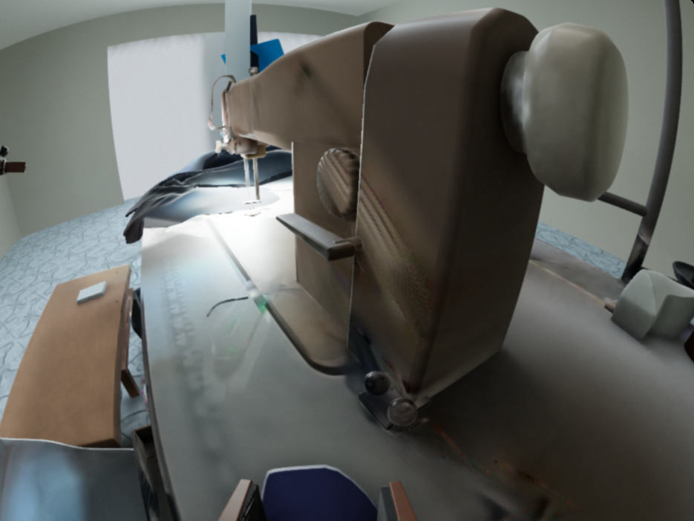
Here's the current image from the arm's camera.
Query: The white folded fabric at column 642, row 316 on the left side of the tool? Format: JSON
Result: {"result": false}
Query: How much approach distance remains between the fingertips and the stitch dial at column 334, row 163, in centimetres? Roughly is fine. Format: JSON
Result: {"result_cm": 10}
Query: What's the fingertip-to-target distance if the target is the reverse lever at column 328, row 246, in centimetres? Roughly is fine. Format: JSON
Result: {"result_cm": 13}
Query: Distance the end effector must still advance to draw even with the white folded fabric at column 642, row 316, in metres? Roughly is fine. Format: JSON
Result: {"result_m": 0.11}
